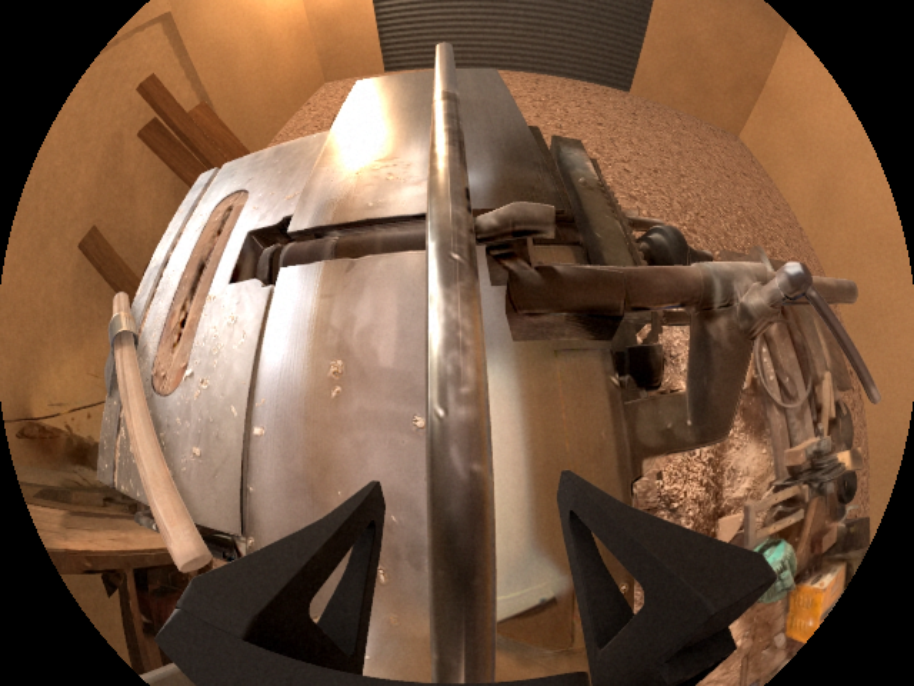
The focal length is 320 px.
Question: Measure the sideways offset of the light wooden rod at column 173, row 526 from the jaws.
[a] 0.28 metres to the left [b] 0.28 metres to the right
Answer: [a] 0.28 metres to the left

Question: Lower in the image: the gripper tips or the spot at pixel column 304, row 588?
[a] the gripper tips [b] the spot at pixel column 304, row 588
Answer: [b] the spot at pixel column 304, row 588

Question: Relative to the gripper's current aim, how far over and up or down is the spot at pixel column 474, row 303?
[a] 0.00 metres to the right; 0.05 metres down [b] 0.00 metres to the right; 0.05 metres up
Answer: [b] 0.00 metres to the right; 0.05 metres up

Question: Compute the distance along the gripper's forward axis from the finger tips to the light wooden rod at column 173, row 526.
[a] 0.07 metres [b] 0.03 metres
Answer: [b] 0.03 metres

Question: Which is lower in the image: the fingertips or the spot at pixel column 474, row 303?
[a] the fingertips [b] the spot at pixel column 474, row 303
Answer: [a] the fingertips

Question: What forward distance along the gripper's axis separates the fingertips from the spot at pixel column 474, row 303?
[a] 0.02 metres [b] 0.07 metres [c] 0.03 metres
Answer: [b] 0.07 metres

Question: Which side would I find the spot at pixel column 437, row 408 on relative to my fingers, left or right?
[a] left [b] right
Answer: [a] left

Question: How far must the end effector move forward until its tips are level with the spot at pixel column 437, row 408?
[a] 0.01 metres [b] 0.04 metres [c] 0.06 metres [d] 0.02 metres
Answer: [b] 0.04 metres

